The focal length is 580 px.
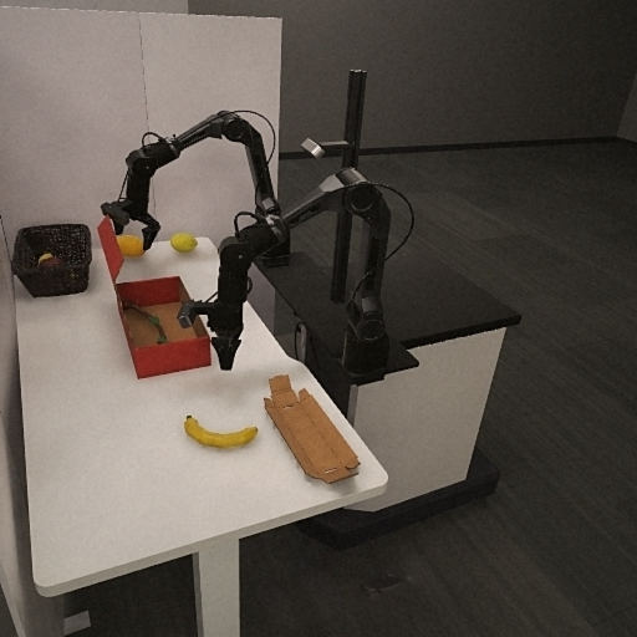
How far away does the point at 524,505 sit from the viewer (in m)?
1.992

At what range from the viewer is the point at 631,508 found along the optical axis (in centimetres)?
201.4

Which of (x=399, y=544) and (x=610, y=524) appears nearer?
(x=399, y=544)

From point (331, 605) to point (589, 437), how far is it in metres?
1.304

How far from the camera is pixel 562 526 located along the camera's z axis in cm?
192.4

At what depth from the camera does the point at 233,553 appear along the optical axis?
1.111 meters

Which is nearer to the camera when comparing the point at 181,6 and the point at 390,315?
the point at 390,315

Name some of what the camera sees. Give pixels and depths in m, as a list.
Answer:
- tray [315, 436]: 1.127 m
- toy banana [238, 438]: 1.078 m
- black basket [31, 276]: 1.463 m

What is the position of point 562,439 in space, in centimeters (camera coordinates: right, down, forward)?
(97.3, 48.3, 230.2)

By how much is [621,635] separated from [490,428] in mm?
858

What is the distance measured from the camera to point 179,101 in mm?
1712

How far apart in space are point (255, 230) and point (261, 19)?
0.978 metres

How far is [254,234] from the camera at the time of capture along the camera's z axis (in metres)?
1.044

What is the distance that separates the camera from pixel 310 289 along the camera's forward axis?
1.624 m

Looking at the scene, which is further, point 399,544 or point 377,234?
point 399,544

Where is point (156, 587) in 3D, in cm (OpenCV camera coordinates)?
(-46.0, 76.4, 163.9)

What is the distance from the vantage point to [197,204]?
188.7cm

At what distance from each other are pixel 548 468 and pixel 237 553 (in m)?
1.457
